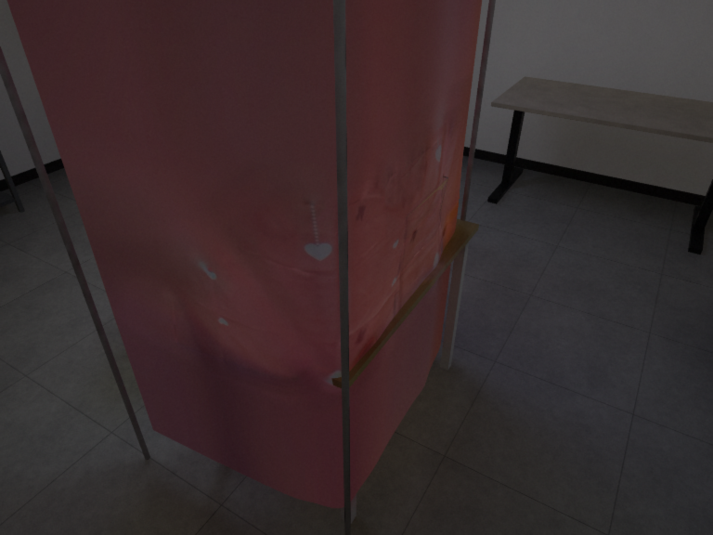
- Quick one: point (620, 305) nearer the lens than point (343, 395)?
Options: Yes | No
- No
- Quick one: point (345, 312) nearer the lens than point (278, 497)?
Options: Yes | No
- Yes
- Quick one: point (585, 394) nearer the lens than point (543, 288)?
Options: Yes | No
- Yes
